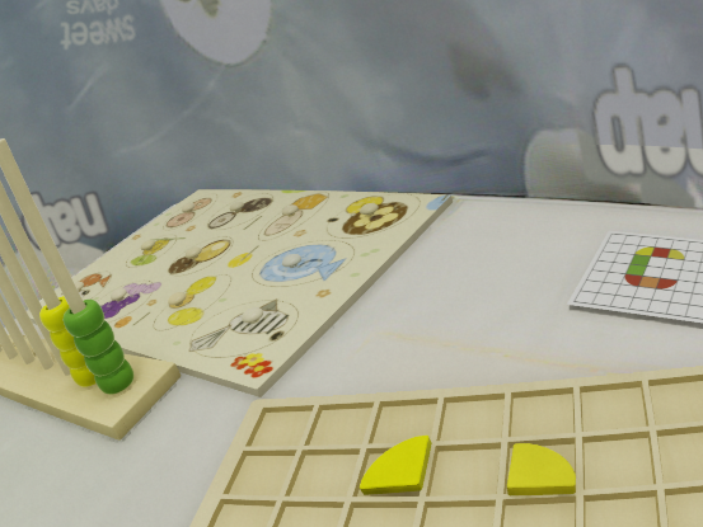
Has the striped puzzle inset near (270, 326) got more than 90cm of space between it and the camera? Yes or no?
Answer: no
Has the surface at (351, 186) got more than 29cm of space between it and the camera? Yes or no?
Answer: yes
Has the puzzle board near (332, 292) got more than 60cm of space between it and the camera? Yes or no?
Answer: no
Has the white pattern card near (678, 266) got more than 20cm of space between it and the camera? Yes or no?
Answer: yes
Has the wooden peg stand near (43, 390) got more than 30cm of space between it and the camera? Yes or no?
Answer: yes
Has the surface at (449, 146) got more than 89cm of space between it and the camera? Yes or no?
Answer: no
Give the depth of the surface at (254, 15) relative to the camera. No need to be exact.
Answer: 50cm
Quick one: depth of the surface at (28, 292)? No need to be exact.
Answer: 36cm
